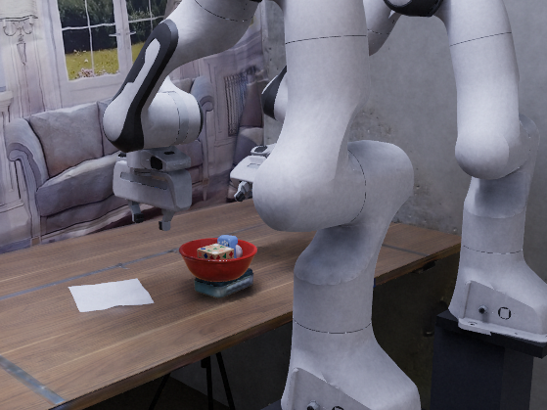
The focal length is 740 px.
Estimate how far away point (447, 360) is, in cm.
142.6
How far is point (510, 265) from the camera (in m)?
1.35
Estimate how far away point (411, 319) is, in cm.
217.3
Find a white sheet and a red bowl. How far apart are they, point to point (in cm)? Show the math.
White sheet: pixel (101, 299), depth ≈ 153.2 cm
Red bowl: pixel (194, 263), depth ≈ 151.6 cm
Gap across the image ≈ 20.7 cm
Depth gap = 153.2 - 151.6 = 1.6 cm
Distance = √(gap across the image² + depth gap²) = √(20.7² + 1.6²) = 20.8 cm
